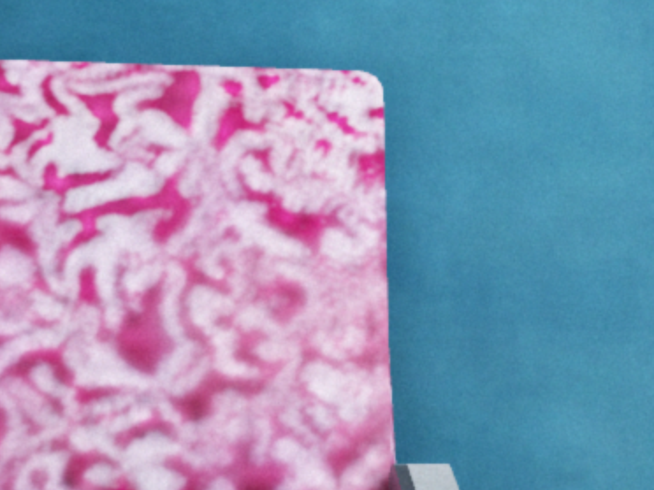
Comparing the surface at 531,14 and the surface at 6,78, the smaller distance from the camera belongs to the surface at 6,78.
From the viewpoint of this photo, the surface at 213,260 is 180 mm away.
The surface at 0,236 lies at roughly 179 mm from the camera.
